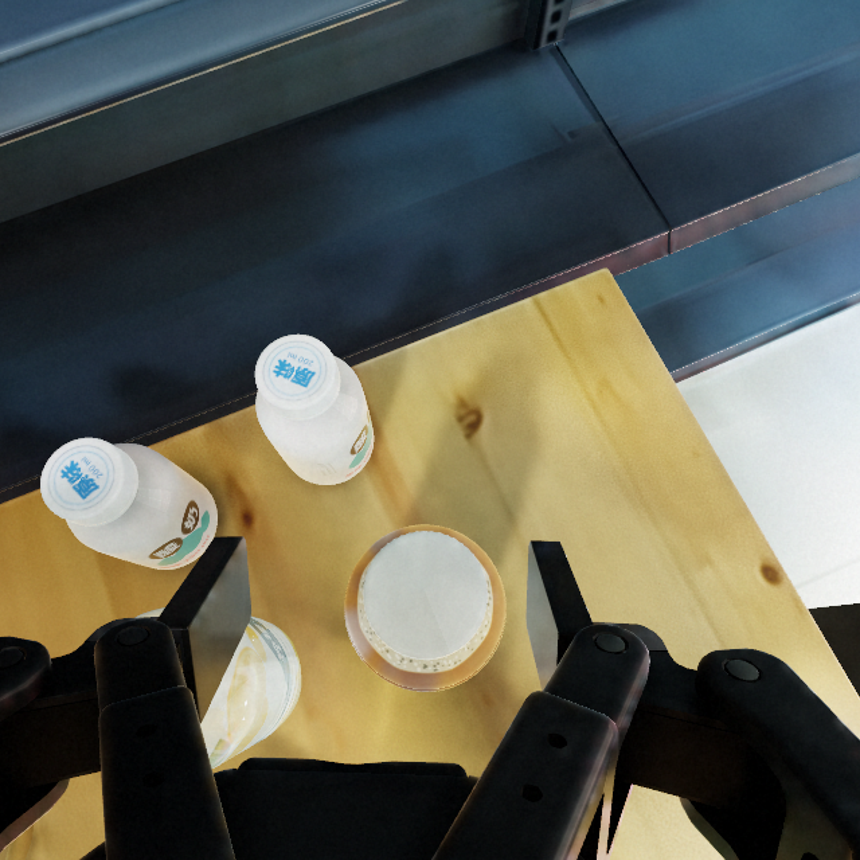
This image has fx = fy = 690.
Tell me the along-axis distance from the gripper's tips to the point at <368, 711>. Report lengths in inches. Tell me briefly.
Along the tool axis, the point at <368, 711> sits beyond the tool tip by 7.2 inches.
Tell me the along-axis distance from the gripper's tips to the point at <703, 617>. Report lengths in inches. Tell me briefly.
Along the tool axis, the point at <703, 617> sits beyond the tool tip by 8.6 inches.
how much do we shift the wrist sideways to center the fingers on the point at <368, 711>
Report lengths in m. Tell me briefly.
The lateral offset of the point at <368, 711> from the gripper fingertips is 0.025 meters left.
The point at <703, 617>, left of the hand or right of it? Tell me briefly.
The point at <703, 617> is positioned to the gripper's right.
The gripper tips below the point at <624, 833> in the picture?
No.
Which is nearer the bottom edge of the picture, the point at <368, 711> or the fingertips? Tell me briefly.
The point at <368, 711> is nearer the bottom of the picture than the fingertips.
